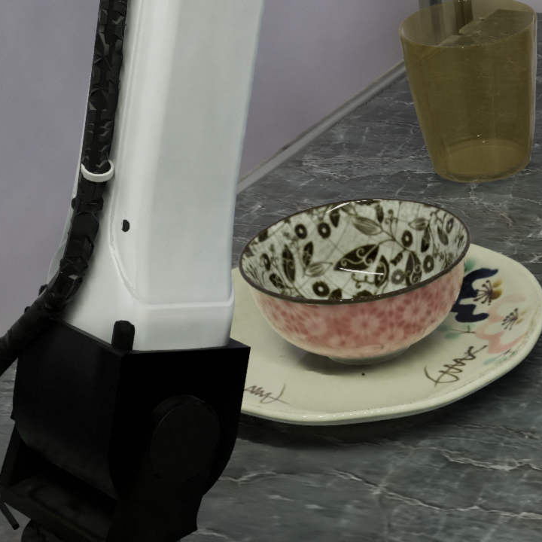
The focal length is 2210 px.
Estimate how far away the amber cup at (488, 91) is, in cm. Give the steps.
Actual size ≈ 7.4 cm
Opposite edges: (411, 91), (535, 91)
Size in the image = 535 − 411 = 124 px
Distance from the camera = focal length × actual size ÷ size in the image = 2210 × 7.4 ÷ 124 = 131.9 cm
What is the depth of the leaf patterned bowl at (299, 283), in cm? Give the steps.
Actual size ≈ 10.7 cm
Opposite edges: (246, 281), (462, 281)
Size in the image = 462 − 246 = 216 px
Distance from the camera = focal length × actual size ÷ size in the image = 2210 × 10.7 ÷ 216 = 109.5 cm
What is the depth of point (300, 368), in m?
1.124
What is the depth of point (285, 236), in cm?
115.4
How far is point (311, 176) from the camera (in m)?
1.370
